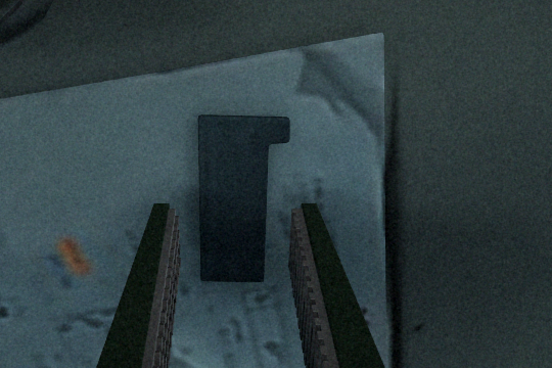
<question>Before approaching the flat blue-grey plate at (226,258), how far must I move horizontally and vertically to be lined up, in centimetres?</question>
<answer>0.3 cm left, 2.0 cm down</answer>
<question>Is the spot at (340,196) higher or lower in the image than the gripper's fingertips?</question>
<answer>higher</answer>
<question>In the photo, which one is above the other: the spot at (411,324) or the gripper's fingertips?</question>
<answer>the gripper's fingertips</answer>
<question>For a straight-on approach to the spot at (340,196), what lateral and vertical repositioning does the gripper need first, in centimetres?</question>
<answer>3.6 cm right, 0.4 cm up</answer>
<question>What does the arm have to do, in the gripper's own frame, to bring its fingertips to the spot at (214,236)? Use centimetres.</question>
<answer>0.7 cm left, 1.1 cm down, 1.7 cm forward</answer>
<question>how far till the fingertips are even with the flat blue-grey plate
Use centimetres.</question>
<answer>1.7 cm</answer>
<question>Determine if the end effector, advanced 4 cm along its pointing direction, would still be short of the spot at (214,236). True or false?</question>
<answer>false</answer>
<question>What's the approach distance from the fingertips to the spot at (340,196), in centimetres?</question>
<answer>2.0 cm</answer>
